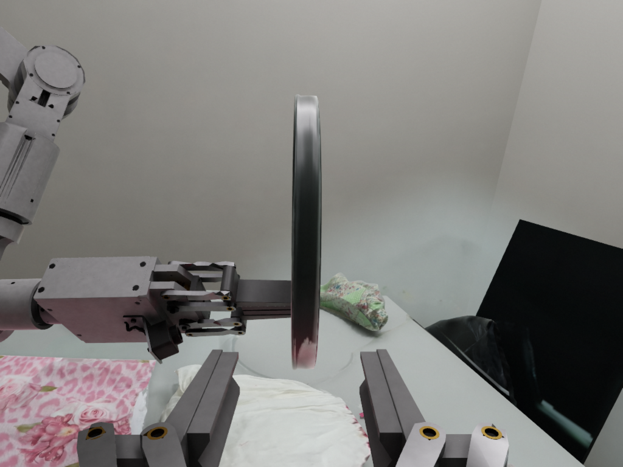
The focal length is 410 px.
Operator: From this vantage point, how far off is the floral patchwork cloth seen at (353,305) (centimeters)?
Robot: That's 82.4 centimeters.
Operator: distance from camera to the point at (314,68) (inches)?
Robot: Roughly 49.8 inches.
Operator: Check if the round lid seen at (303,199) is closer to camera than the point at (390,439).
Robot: No
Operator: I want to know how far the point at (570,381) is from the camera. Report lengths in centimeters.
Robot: The depth is 79.5 centimeters.
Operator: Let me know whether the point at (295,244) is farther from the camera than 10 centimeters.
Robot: Yes
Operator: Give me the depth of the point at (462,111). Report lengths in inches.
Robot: It's about 56.8 inches away.
